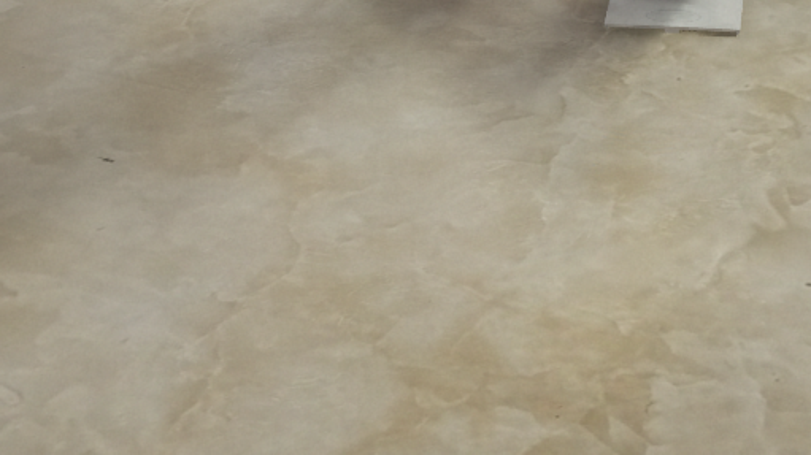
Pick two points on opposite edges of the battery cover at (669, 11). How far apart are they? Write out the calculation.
Real size ≈ 4.8 cm
Edge pixels: (608, 10), (740, 13)
Size in pixels = √((740 − 608)² + (13 − 10)²) = 132 px
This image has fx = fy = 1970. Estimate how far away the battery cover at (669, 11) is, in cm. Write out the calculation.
Distance from the camera = focal length × real size / size in pixels = 1970 × 4.8 / 132 = 71.6 cm
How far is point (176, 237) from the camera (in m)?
0.589
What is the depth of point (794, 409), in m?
0.509
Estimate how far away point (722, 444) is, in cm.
49.7
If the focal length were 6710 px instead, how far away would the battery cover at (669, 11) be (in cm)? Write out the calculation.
Distance from the camera = focal length × real size / size in pixels = 6710 × 4.8 / 132 = 244.0 cm
